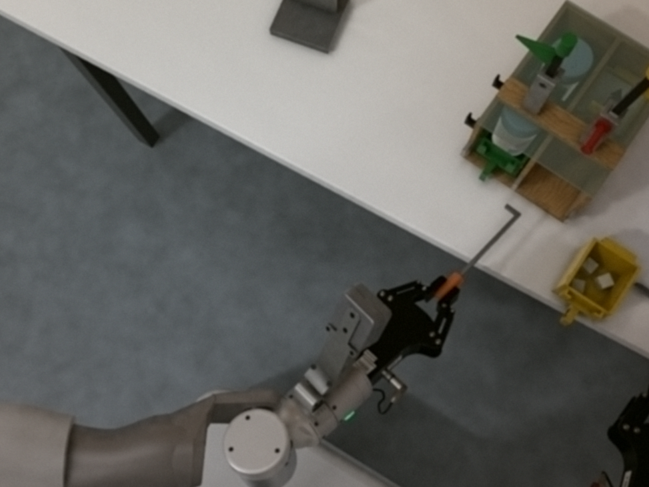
Can you estimate how far the green flag near (564, 47) is from the orange-handled rod near (456, 277)? Tell me briefly. approx 25.5 cm
Looking at this photo, what's the depth of the green flag near (564, 47)? Answer in a sentence. It's about 56.6 cm away.
Please tell me the depth of the yellow bin near (607, 252) as seen from the camera. Tell me briefly. Somewhere near 70.7 cm.
I want to know how far the yellow flag near (646, 87) is from the camera. Tell me briefly. Approximately 54.5 cm.
Estimate depth: the orange-handled rod near (456, 277). Tell me briefly. Maybe 69.3 cm.
What is the depth value of the green bin near (484, 149)? Answer in a sentence. The green bin near (484, 149) sits about 73.5 cm away.
